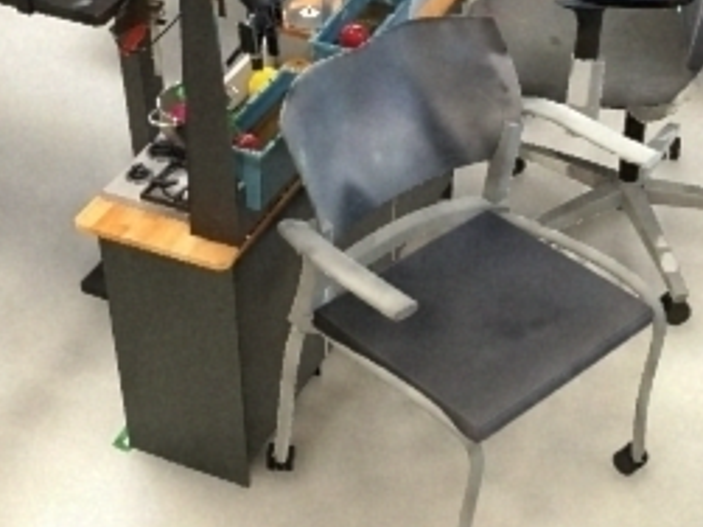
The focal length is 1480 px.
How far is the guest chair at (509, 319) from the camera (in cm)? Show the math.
True size ≈ 64.6 cm
Endpoints: (291, 312), (666, 325)
Size in the image = √((666 - 291)² + (325 - 312)²) = 375 px
Depth = focal length × true size / size in the image = 1480 × 64.6 / 375 = 255.0 cm
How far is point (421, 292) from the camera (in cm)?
252.9
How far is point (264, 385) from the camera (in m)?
2.735
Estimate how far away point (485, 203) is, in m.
2.736
